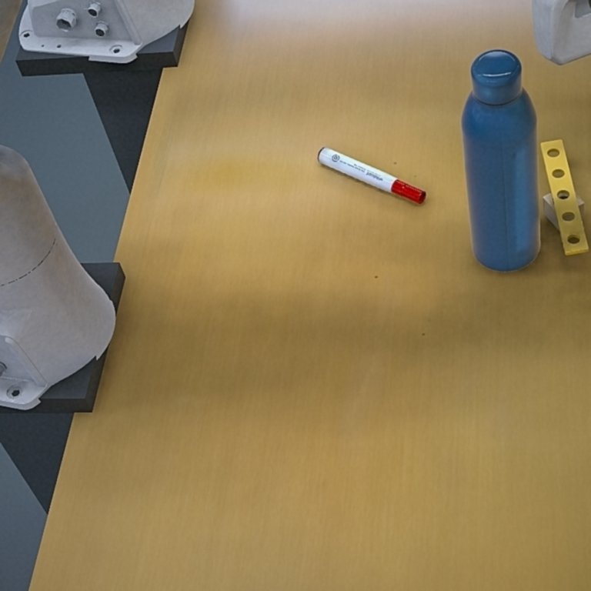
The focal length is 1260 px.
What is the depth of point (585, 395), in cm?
115.0
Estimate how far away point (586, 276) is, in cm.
123.4
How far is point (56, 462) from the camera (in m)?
1.350
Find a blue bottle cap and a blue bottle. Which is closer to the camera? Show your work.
Blue bottle cap: at (502, 72), depth ~ 107.6 cm
Blue bottle: at (510, 230), depth ~ 120.3 cm
Comparison: 107.6 < 120.3
Closer: blue bottle cap
